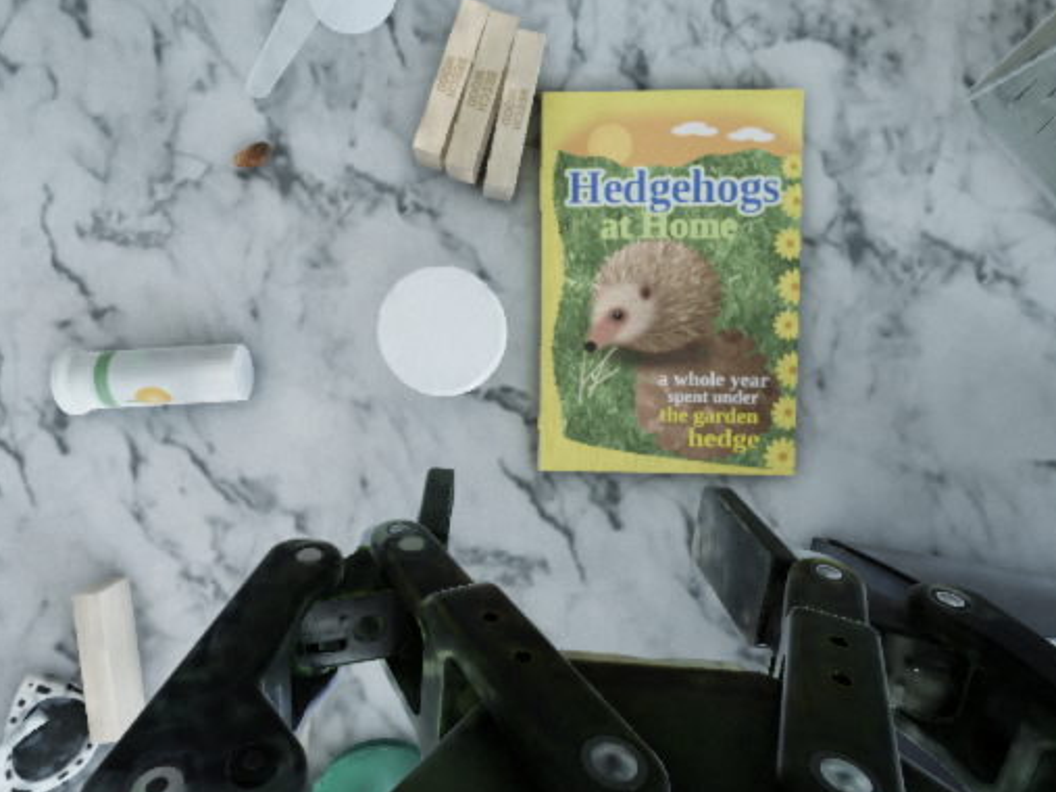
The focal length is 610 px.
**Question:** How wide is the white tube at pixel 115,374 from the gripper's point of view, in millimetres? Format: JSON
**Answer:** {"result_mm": 28}

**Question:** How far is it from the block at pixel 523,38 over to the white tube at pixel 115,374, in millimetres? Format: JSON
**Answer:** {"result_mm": 254}

